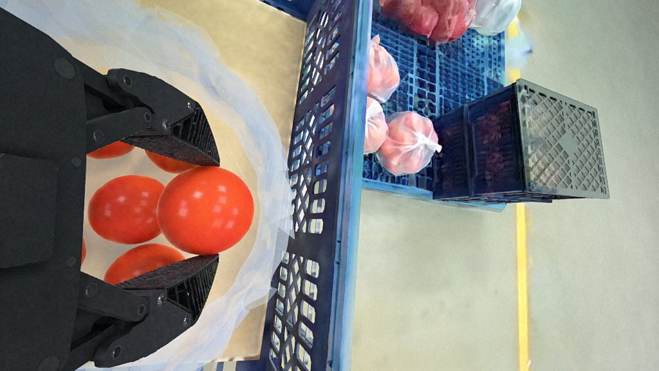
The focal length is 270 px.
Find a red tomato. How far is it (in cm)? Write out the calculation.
Location: (213, 197)
Edges: (205, 166), (205, 254)
Apparent span = 254 - 166 = 88 px
Real span ≈ 5.6 cm
Distance from the camera = focal length × real span / apparent span = 270 × 5.6 / 88 = 17.2 cm
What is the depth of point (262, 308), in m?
0.303
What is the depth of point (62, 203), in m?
0.062
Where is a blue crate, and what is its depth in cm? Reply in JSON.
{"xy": [336, 261], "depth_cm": 20.8}
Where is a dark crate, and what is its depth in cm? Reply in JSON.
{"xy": [515, 183], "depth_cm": 79.3}
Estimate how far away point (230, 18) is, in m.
0.329
